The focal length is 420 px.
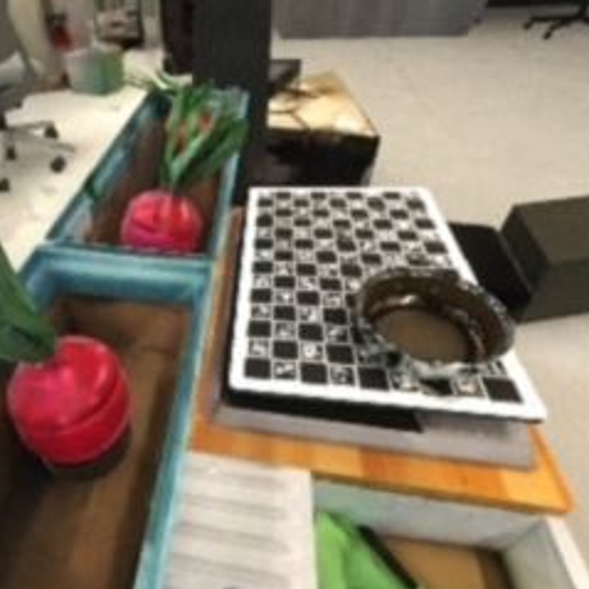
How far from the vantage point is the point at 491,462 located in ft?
1.136

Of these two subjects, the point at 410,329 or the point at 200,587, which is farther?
the point at 410,329

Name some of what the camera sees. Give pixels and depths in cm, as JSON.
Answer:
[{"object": "metal pot", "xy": [452, 346], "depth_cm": 36.0}, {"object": "dark box", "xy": [555, 252], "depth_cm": 121.7}, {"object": "red radish", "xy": [48, 410], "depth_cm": 13.9}]

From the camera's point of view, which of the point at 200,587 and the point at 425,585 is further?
the point at 425,585

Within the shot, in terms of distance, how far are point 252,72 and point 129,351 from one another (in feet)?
1.161

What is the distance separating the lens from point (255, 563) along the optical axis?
0.264m

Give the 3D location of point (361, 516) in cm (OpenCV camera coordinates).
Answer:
(3.8, 16.8, 35.7)

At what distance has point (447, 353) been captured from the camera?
0.354 meters

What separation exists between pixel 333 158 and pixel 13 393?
972 mm

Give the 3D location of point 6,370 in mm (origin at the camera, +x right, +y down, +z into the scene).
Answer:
(-131, 35, 160)

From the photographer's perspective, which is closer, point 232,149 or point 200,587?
point 232,149

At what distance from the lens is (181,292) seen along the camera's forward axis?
0.208 meters

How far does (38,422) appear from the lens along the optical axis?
13.8cm

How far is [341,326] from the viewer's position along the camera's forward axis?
1.191 ft

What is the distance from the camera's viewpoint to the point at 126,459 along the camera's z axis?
18.5 cm

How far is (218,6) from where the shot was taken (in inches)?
15.75

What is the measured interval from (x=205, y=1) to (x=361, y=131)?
0.644 metres

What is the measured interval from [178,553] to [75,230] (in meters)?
0.209
